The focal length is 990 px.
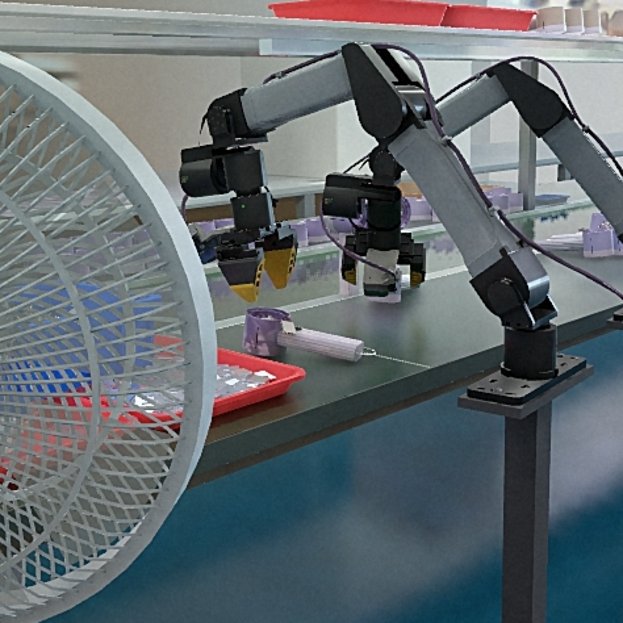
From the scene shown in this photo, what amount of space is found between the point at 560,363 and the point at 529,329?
11.7 centimetres

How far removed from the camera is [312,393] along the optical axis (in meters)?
1.23

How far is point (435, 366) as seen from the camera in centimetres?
139.3

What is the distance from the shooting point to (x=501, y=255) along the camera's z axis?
1.15m

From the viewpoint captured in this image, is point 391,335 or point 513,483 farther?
point 391,335

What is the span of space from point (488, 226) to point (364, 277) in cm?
47.2

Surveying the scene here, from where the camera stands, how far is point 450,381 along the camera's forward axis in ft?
4.47

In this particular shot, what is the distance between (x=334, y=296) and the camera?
70.95 inches

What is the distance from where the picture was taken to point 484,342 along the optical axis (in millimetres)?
1457

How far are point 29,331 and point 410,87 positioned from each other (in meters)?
0.76

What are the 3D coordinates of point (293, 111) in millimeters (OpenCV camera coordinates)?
(-23, -262, 1286)

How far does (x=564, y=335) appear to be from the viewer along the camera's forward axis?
156.8 centimetres

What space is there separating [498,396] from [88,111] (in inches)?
25.63

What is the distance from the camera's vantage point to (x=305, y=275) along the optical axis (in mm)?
2089

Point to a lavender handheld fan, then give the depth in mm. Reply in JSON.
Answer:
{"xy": [262, 333], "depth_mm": 1385}

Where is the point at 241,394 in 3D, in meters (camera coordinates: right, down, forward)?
(-0.081, 0.096, 1.144)

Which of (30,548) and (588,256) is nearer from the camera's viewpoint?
(30,548)

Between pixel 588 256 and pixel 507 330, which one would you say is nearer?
pixel 507 330
